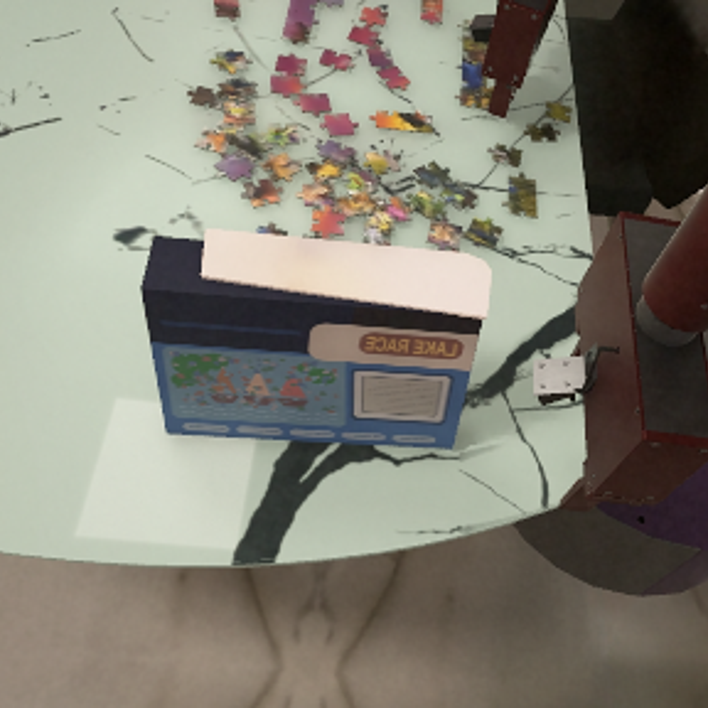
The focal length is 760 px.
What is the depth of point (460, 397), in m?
0.57
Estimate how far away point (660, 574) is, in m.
1.23
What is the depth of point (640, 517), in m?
1.14
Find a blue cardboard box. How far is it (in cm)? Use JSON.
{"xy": [345, 362], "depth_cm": 52.8}
